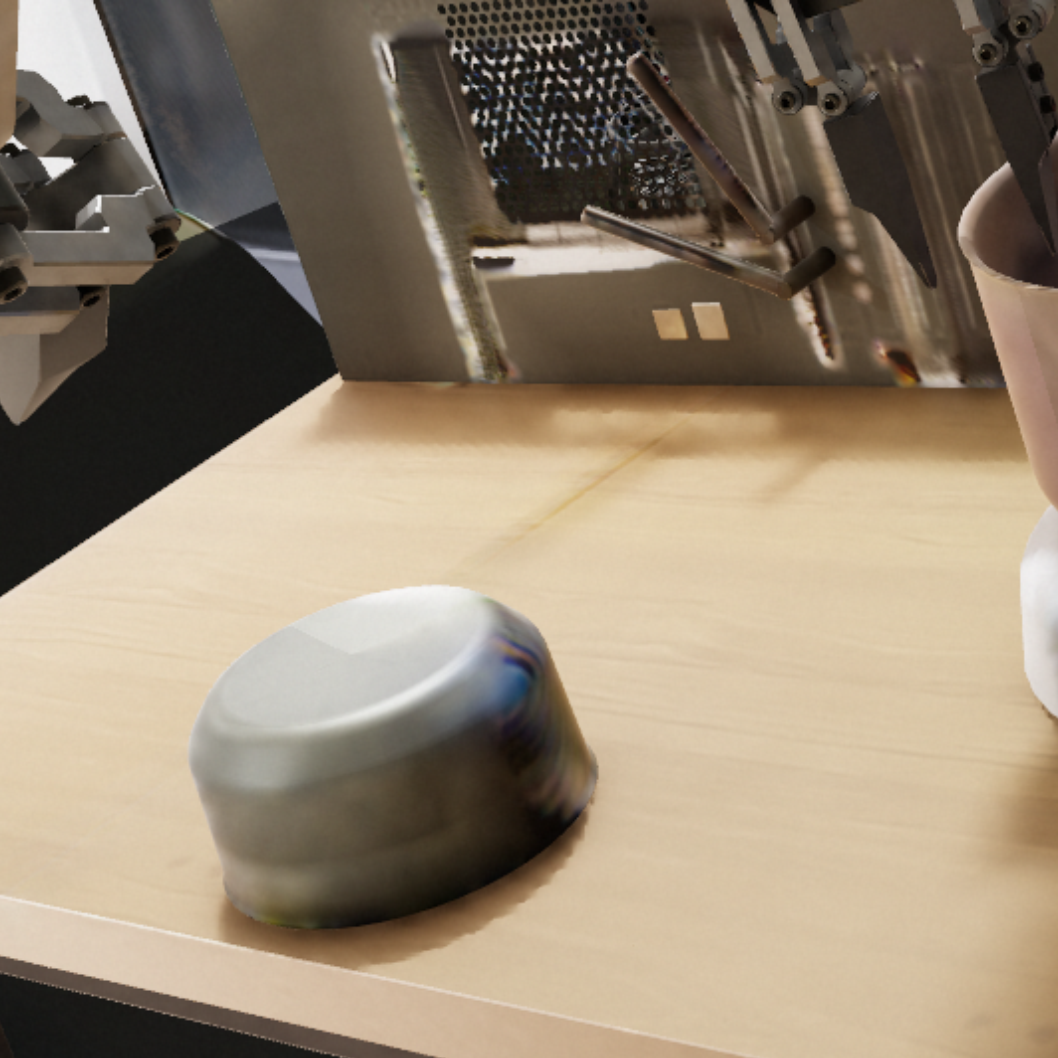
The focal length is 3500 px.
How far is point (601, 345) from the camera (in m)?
1.383
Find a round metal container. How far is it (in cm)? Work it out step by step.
Pixel: (335, 716)
Edge pixels: (205, 815), (566, 695)
Span in the image = sqrt((566 - 205)^2 + (815 - 695)^2) = 380 px
Actual span ≈ 11.5 cm
Distance = focal length * actual span / span in the image = 3500 * 11.5 / 380 = 105.9 cm
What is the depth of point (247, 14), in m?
1.422
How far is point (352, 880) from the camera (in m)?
1.036
